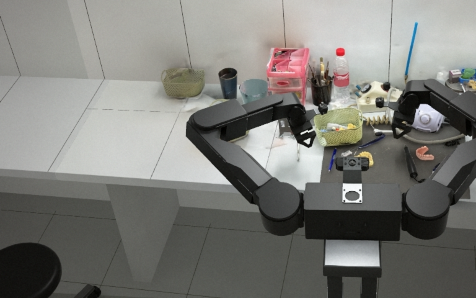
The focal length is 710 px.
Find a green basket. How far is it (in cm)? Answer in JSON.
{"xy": [177, 85], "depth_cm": 284.0}
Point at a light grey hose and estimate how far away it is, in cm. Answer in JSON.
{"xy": [418, 141], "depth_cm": 252.0}
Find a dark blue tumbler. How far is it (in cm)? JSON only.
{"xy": [231, 74], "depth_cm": 281.9}
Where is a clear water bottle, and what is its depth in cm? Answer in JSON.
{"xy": [338, 66], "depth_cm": 265.5}
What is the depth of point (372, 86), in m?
2.691
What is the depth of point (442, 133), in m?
2.560
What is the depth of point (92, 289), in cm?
301.3
